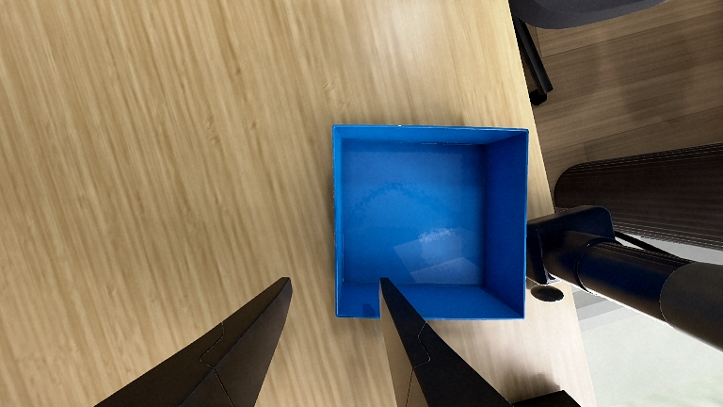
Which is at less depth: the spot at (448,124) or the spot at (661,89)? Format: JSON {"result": "spot at (448,124)"}
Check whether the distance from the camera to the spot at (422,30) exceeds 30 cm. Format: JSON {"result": false}
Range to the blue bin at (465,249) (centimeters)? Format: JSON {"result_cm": 18.3}
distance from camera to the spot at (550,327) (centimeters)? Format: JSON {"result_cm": 19.0}
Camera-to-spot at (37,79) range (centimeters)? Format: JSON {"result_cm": 17.3}
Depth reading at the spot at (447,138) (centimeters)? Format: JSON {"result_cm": 16.3}
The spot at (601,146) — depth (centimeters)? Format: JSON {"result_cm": 92.8}
